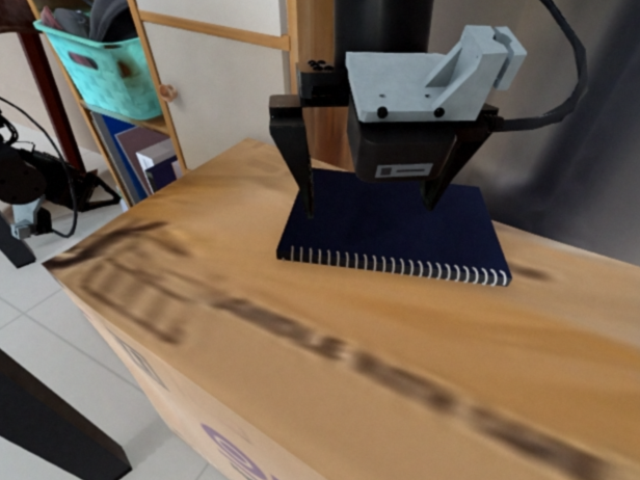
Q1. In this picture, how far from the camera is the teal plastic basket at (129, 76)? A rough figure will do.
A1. 58 cm.

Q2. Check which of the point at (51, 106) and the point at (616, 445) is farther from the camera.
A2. The point at (51, 106).

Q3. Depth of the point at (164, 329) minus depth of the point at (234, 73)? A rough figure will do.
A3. -21 cm.

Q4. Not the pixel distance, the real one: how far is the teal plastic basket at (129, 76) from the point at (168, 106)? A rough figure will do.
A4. 8 cm.

